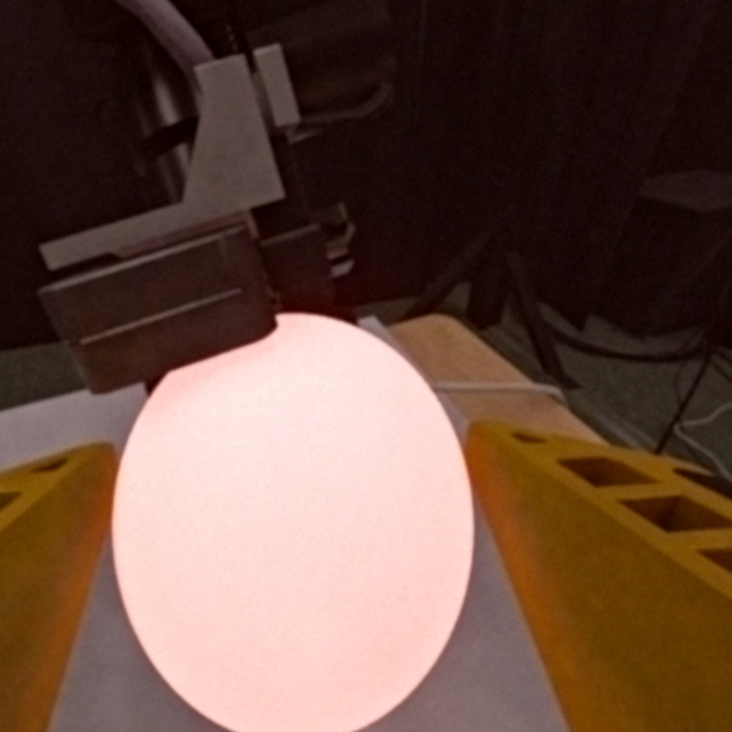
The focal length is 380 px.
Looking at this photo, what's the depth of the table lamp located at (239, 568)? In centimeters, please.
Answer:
5.9cm
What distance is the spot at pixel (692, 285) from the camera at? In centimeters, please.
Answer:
135.1cm
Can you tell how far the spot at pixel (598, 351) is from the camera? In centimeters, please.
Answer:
138.1cm
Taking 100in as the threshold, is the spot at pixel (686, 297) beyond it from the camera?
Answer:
no
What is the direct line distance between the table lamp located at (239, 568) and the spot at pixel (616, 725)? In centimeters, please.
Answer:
5.9cm
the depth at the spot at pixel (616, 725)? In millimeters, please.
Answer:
75mm
